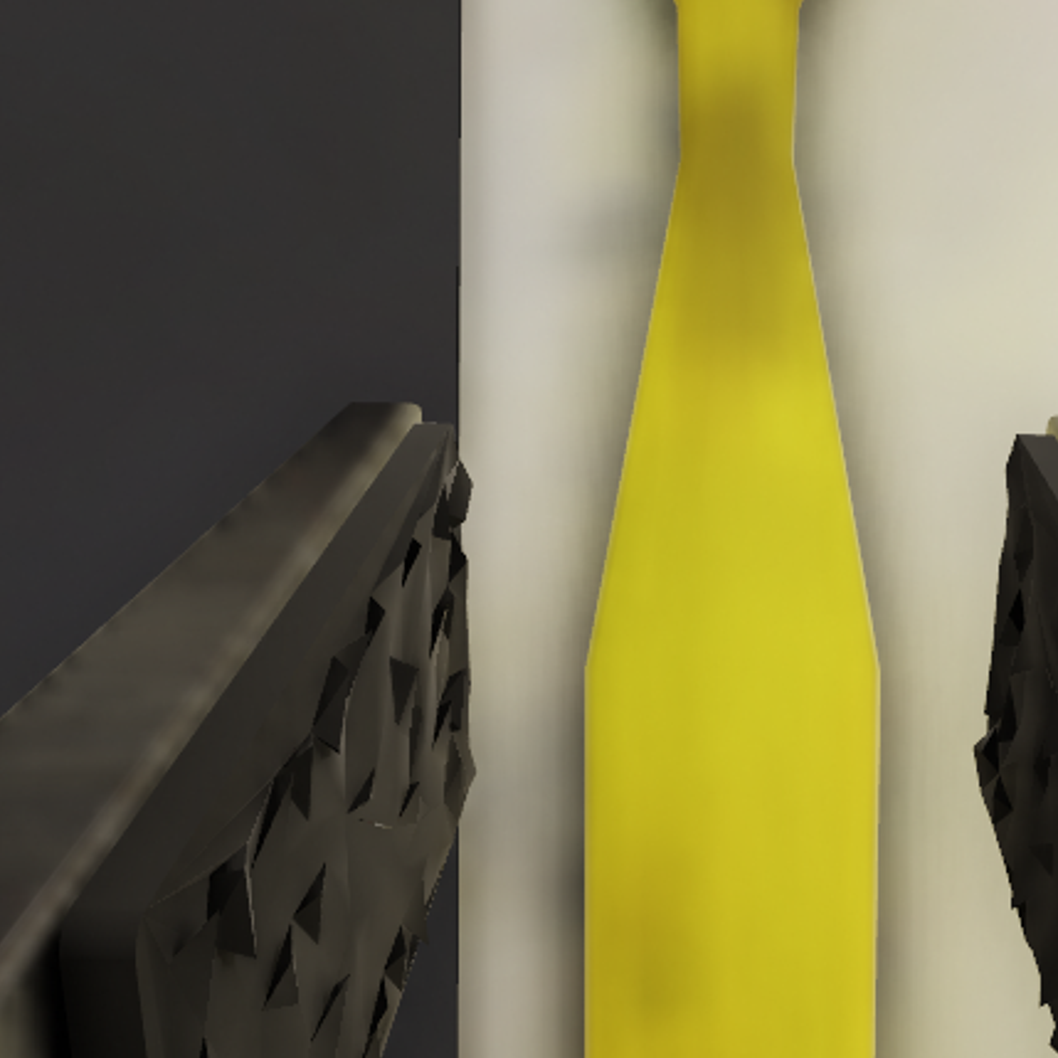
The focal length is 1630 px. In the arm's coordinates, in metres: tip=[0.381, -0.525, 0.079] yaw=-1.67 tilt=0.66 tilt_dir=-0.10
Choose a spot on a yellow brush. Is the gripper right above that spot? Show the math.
Yellow brush: pixel (721, 930)
Going straight down, the gripper lands at: (728, 716)
Offset right in the image ≈ -0.001 m
Offset up in the image ≈ -0.015 m
Image right, in the arm's axes = (cos(yaw), sin(yaw)) = (cos(-1.67), sin(-1.67)) = (-0.099, -0.995)
Image up, in the arm's axes = (-sin(yaw), cos(yaw)) = (0.995, -0.099)
Move = offset right · image right + offset up · image up = -0.001 · (-0.099, -0.995) + (-0.015) · (0.995, -0.099) = (-0.015, 0.002) m
New position = tip + move = (0.381, -0.525) + (-0.015, 0.002) = (0.366, -0.523) m
Length of the move = √((-0.015)² + 0.002²) = 0.015 m
Lined up (within 0.02 m)? 0.015 < 0.02, so yes
